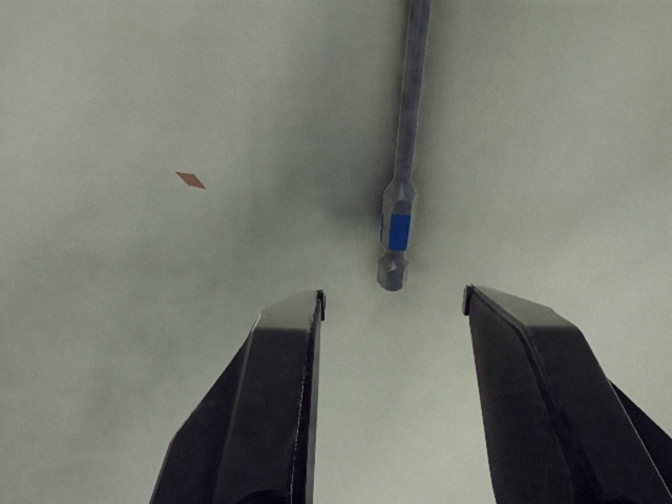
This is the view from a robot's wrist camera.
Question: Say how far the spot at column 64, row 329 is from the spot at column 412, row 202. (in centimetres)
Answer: 9.4

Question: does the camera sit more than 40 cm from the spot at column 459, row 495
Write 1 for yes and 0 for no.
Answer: 0

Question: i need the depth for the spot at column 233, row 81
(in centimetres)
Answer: 10.9

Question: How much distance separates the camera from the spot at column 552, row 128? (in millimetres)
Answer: 119

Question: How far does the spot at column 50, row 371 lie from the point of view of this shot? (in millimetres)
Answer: 161

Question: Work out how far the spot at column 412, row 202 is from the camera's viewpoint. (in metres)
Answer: 0.121

